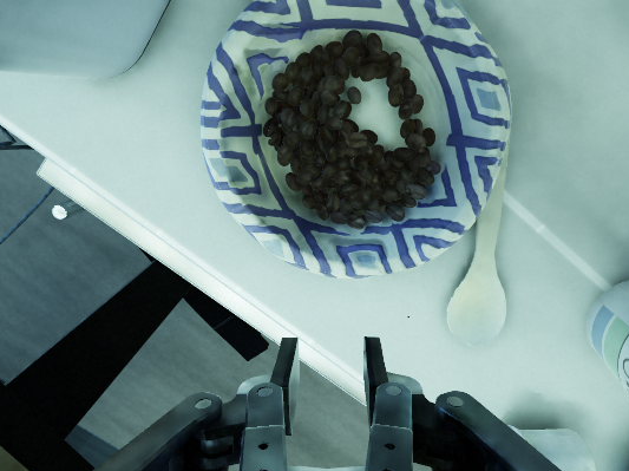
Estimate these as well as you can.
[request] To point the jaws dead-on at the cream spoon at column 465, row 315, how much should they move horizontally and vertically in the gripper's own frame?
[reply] 0.08 m right / 0.02 m down
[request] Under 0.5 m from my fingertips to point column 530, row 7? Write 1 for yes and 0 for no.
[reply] 1
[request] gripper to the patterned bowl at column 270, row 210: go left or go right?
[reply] Left
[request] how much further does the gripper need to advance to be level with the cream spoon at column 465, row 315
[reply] About 0.08 m
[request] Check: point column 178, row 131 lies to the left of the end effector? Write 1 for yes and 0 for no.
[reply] 1
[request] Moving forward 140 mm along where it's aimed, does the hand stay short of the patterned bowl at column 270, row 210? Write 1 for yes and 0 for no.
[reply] 0
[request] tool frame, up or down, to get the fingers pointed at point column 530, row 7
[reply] Up
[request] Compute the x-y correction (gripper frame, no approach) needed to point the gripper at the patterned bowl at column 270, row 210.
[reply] 0.03 m left / 0.05 m up
